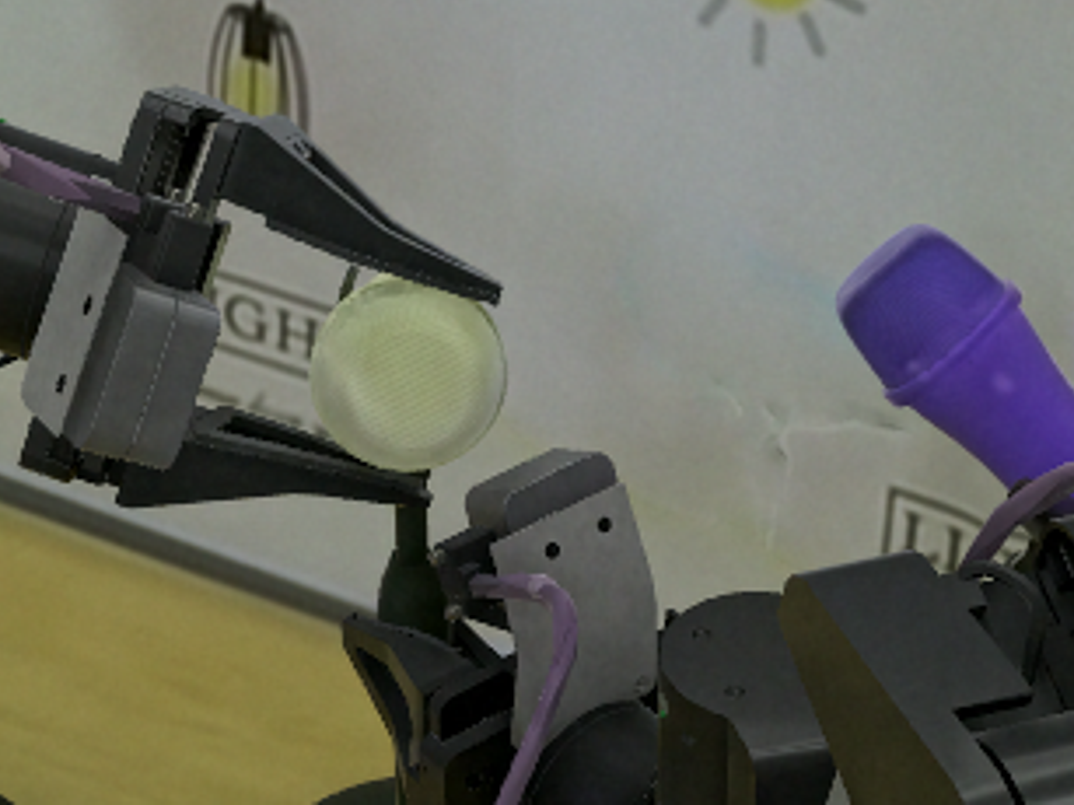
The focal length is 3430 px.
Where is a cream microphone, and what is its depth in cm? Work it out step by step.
Pixel: (400, 400)
Edge pixels: (312, 348), (499, 405)
Apparent span = √((499 - 312)² + (405 - 348)²) = 195 px
Real span ≈ 5.3 cm
Distance = focal length × real span / apparent span = 3430 × 5.3 / 195 = 93.2 cm
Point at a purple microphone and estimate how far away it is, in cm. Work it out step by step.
Pixel: (960, 362)
Edge pixels: (919, 412), (1036, 332)
Apparent span = √((1036 - 919)² + (412 - 332)²) = 142 px
Real span ≈ 4.1 cm
Distance = focal length × real span / apparent span = 3430 × 4.1 / 142 = 99.0 cm
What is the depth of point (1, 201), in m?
0.873
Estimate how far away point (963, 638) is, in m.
0.743
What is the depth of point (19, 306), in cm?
87.5
